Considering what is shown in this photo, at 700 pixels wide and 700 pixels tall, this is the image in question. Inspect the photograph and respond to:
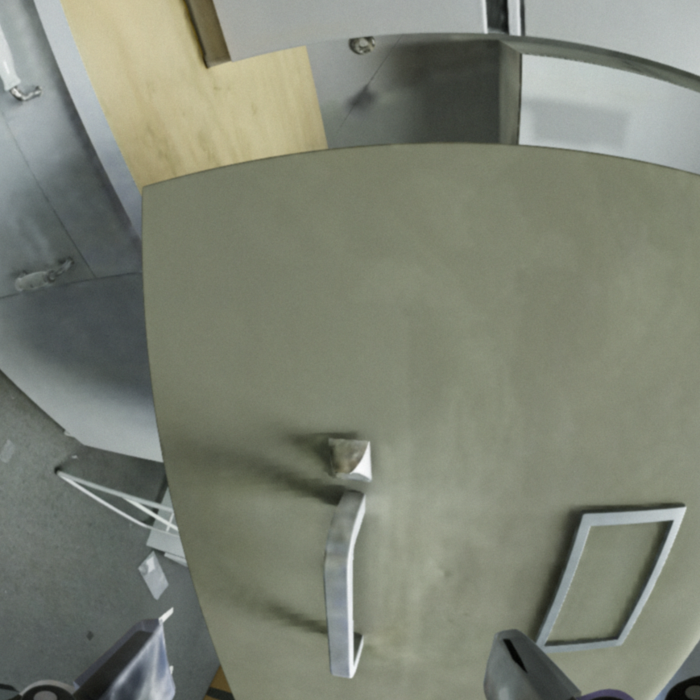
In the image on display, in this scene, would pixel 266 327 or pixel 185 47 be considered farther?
pixel 185 47

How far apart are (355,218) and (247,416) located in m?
0.085

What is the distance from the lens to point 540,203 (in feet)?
0.366

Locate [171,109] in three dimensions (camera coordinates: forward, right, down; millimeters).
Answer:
(315, -178, -247)

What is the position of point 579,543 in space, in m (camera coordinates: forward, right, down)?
(0.123, 0.093, 0.076)

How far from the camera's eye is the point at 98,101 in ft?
0.731

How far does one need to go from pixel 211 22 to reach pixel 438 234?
42.0cm

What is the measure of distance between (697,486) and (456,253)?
0.142 m

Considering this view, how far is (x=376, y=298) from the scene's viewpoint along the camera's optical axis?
130 mm

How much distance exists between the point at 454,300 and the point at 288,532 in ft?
0.382

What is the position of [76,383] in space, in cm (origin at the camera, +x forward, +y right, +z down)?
(66.5, -56.8, 6.3)

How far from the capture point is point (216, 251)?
140mm

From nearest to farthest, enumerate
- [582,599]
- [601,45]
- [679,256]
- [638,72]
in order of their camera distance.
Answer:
[679,256]
[582,599]
[601,45]
[638,72]

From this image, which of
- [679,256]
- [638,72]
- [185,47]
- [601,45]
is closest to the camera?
[679,256]

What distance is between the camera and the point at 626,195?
103mm

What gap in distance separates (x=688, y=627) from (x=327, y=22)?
0.550 meters

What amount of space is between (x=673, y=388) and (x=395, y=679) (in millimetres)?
199

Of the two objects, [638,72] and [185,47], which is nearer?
[185,47]

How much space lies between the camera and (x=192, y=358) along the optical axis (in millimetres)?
150

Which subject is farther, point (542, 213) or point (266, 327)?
point (266, 327)

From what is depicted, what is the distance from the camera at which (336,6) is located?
0.277 meters

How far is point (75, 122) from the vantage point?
254mm

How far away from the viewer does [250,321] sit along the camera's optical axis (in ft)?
0.463
